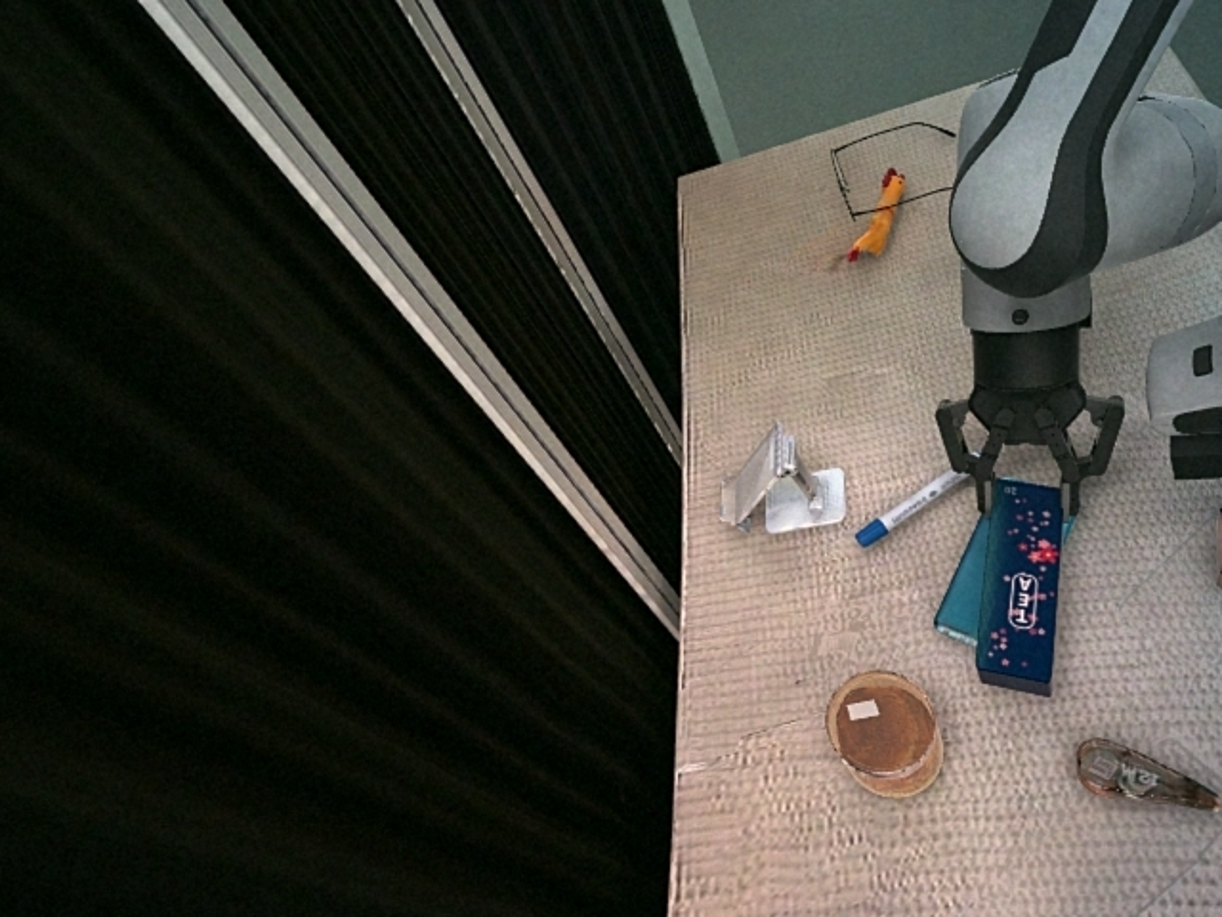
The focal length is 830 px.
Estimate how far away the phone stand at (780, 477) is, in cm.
81.0
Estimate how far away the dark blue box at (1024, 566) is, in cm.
69.4
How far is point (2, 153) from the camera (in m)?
0.31
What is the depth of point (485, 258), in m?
0.74
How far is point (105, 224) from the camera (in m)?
0.35
